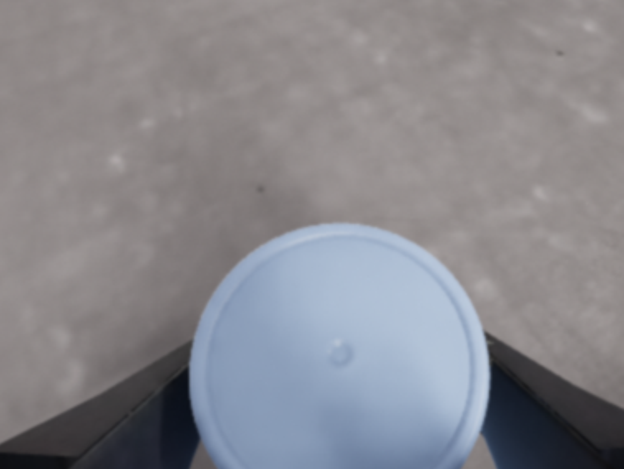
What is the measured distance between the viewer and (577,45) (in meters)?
0.33

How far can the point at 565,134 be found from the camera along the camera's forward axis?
28.8 cm

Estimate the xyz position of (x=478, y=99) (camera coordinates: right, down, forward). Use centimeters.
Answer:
(10.6, -8.6, 30.6)

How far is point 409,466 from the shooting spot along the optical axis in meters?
0.09

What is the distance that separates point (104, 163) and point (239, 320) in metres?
0.23

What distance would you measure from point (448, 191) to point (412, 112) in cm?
6.2

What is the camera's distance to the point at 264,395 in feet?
0.30

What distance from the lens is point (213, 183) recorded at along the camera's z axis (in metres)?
0.28

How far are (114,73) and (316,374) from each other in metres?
0.30

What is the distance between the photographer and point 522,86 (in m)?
0.31

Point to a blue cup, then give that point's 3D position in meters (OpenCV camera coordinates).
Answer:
(323, 323), at (0.003, 0.017, 0.097)

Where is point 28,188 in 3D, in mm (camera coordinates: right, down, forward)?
(-157, -27, 291)

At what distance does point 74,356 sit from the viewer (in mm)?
240

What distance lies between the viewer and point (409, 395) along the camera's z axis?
90 mm
